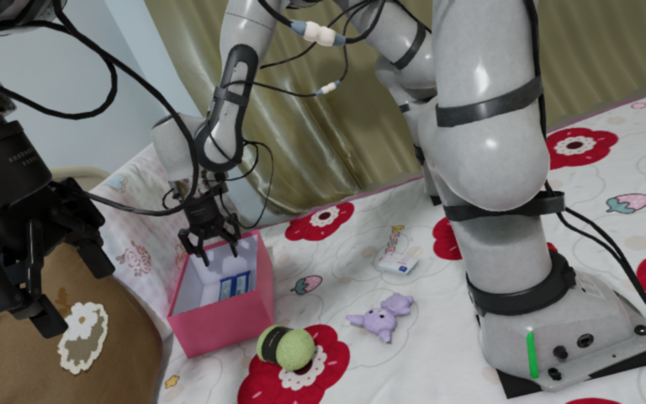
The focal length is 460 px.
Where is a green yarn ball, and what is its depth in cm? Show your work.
Position in the image: (288, 349)
Endpoints: (257, 342), (313, 353)
Size in the image = sqrt((313 - 257)^2 + (353 - 342)^2) = 57 px
Real size: about 11.2 cm
Depth = focal length * real size / size in the image = 460 * 11.2 / 57 = 90.4 cm
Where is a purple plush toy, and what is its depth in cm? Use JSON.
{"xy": [382, 316], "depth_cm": 84.0}
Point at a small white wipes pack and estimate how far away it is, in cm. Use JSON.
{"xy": [399, 265], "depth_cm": 98.6}
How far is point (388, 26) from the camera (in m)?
1.02
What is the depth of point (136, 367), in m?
0.87
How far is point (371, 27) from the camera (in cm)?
41.6
